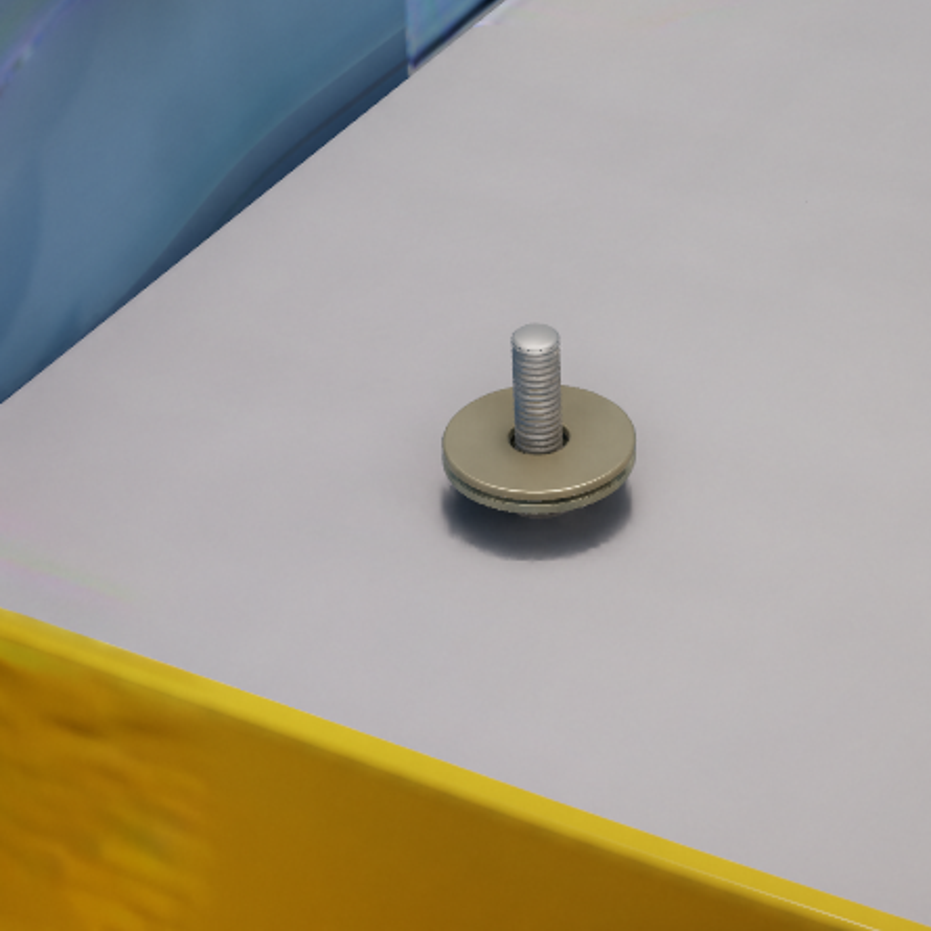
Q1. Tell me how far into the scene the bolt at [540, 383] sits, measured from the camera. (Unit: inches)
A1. I'd estimate 24.7 inches.

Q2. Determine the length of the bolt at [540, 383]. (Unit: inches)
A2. Probably 0.9 inches.

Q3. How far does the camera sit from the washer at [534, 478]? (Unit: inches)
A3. Somewhere near 24.7 inches.

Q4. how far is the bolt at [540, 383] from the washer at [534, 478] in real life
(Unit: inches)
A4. They're about 0.6 inches apart.

